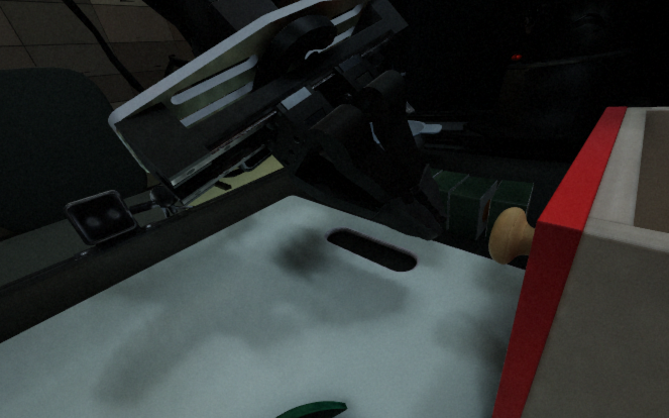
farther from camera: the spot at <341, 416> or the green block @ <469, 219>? I'd go with the green block @ <469, 219>.
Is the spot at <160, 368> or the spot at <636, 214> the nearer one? The spot at <636, 214> is in front.
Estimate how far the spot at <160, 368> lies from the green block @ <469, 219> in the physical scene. Around 21.0 cm, point to point.
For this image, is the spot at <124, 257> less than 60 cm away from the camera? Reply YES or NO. YES
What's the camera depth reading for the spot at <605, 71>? That's 26.2 cm.
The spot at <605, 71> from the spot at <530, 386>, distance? Approximately 36.3 cm.
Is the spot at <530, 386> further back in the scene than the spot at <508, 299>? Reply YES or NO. NO
